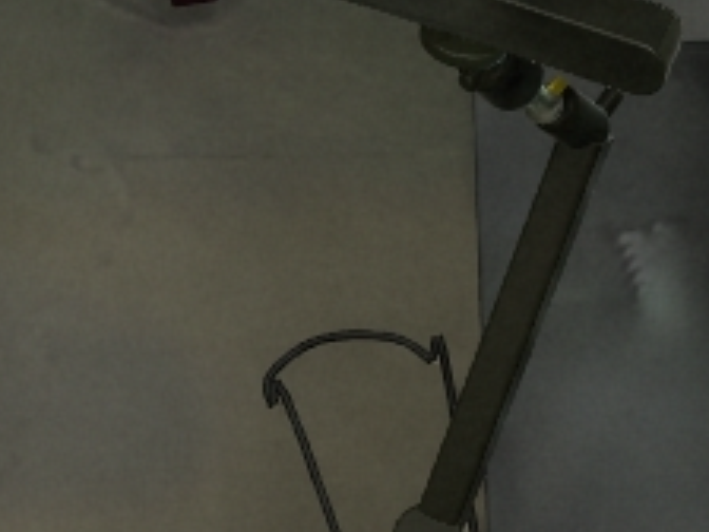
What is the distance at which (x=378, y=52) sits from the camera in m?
3.411

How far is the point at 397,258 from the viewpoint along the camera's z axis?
11.020 feet

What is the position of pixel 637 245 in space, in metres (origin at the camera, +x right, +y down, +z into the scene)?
(0.136, -0.010, 2.475)

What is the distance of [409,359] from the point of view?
3334 mm

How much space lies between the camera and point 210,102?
11.166ft

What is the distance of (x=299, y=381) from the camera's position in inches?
131.17

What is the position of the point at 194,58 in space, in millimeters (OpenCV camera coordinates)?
(-106, -138, 3415)

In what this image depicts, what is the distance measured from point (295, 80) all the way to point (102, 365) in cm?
23.4

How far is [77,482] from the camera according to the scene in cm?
331.4

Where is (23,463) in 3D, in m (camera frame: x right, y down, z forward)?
(-0.213, 0.127, 3.320)

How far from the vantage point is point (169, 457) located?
331.7cm

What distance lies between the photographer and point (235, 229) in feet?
11.060

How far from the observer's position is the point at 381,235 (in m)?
3.365
